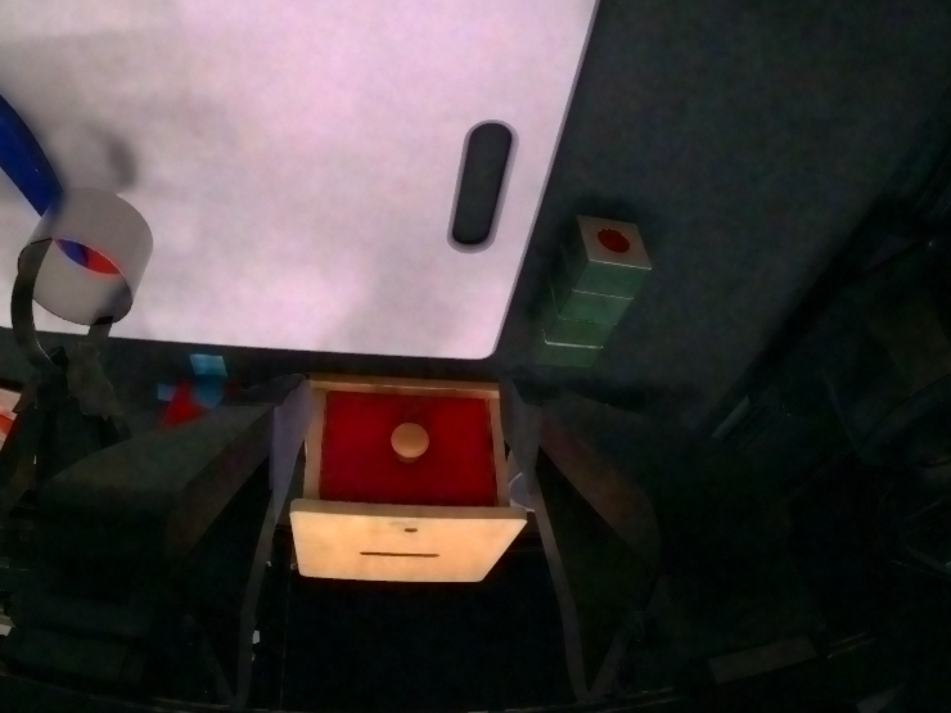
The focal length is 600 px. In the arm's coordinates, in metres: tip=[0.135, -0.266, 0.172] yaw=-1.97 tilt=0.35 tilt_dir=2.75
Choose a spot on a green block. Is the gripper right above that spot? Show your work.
Green block: pixel (549, 317)
Going straight down, the gripper lands at: (403, 79)
Gap right in the image ≈ 0.082 m
Gap up in the image ≈ -0.133 m
Image right, in the arm's axes = (cos(yaw), sin(yaw)) = (cos(-1.97), sin(-1.97)) = (-0.389, -0.921)
Image up, in the arm's axes = (-sin(yaw), cos(yaw)) = (0.921, -0.389)
Move = gap right * image right + gap up * image up = 0.082 * (-0.389, -0.921) + (-0.133) * (0.921, -0.389) = (-0.154, -0.024) m
New position = tip + move = (0.135, -0.266) + (-0.154, -0.024) = (-0.019, -0.290) m
Length of the move = sqrt((-0.154)^2 + (-0.024)^2) = 0.156 m
Lined up (within 0.02 m)? 0.156 >= 0.02, so no
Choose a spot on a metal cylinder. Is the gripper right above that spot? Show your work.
Metal cylinder: pixel (82, 297)
Going straight down, the gripper lands at: (403, 79)
Gap right in the image ≈ -0.153 m
Gap up in the image ≈ -0.072 m
Image right, in the arm's axes = (cos(yaw), sin(yaw)) = (cos(-1.97), sin(-1.97)) = (-0.389, -0.921)
Image up, in the arm's axes = (-sin(yaw), cos(yaw)) = (0.921, -0.389)
Move = gap right * image right + gap up * image up = -0.153 * (-0.389, -0.921) + (-0.072) * (0.921, -0.389) = (-0.007, 0.169) m
New position = tip + move = (0.135, -0.266) + (-0.007, 0.169) = (0.128, -0.097) m
Length of the move = sqrt((-0.007)^2 + 0.169^2) = 0.169 m
Lined up (within 0.02 m)? 0.169 >= 0.02, so no
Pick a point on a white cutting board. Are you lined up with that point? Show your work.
White cutting board: pixel (276, 183)
Going straight down, the gripper lands at: (403, 79)
Gap right in the image ≈ -0.062 m
Gap up in the image ≈ -0.056 m
Image right, in the arm's axes = (cos(yaw), sin(yaw)) = (cos(-1.97), sin(-1.97)) = (-0.389, -0.921)
Image up, in the arm's axes = (-sin(yaw), cos(yaw)) = (0.921, -0.389)
Move = gap right * image right + gap up * image up = -0.062 * (-0.389, -0.921) + (-0.056) * (0.921, -0.389) = (-0.027, 0.079) m
New position = tip + move = (0.135, -0.266) + (-0.027, 0.079) = (0.108, -0.187) m
Length of the move = sqrt((-0.027)^2 + 0.079^2) = 0.083 m
Lined up (within 0.02 m)? 0.083 >= 0.02, so no
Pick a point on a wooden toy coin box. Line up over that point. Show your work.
Wooden toy coin box: pixel (423, 487)
Going straight down, the gripper lands at: (403, 79)
Gap right in the image ≈ 0.013 m
Gap up in the image ≈ -0.239 m
Image right, in the arm's axes = (cos(yaw), sin(yaw)) = (cos(-1.97), sin(-1.97)) = (-0.389, -0.921)
Image up, in the arm's axes = (-sin(yaw), cos(yaw)) = (0.921, -0.389)
Move = gap right * image right + gap up * image up = 0.013 * (-0.389, -0.921) + (-0.239) * (0.921, -0.389) = (-0.225, 0.081) m
New position = tip + move = (0.135, -0.266) + (-0.225, 0.081) = (-0.090, -0.185) m
Length of the move = sqrt((-0.225)^2 + 0.081^2) = 0.239 m
Lined up already (within 0.02 m)? 0.239 >= 0.02, so no
